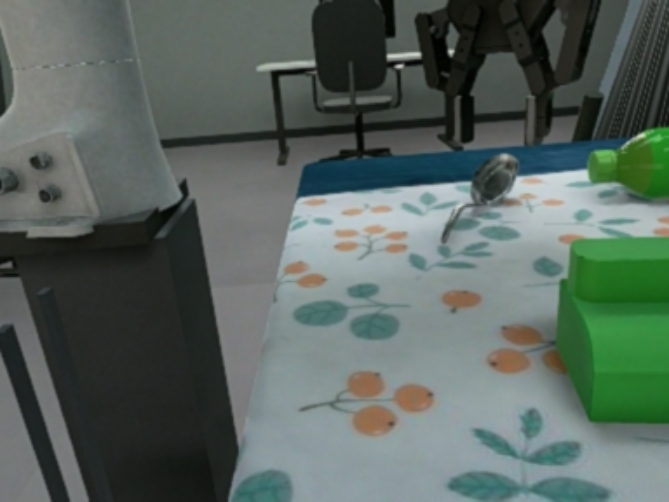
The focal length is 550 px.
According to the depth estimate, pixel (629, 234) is 16.6 inches from the camera.
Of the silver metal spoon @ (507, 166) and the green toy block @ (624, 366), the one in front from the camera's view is the green toy block.
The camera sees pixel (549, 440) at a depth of 8.7 inches.
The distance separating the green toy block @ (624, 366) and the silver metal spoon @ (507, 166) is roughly 13.8 inches.
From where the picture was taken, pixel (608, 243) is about 10.0 inches away.
